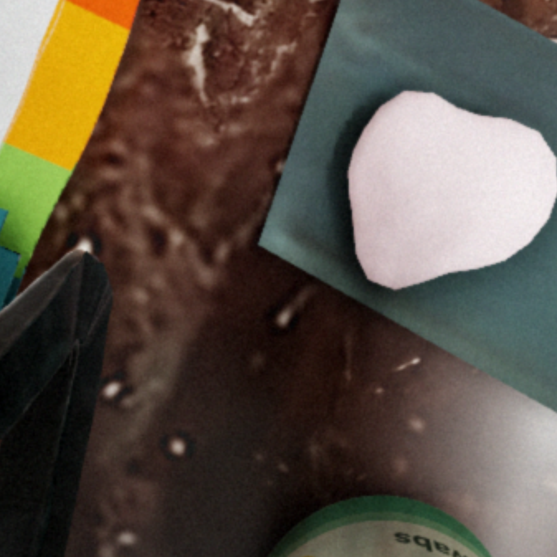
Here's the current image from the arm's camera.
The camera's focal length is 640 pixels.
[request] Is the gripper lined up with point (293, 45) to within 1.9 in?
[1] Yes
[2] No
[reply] 1
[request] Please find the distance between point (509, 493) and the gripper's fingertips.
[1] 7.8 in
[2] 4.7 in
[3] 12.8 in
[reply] 2
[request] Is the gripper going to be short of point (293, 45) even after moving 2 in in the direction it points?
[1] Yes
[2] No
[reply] 1
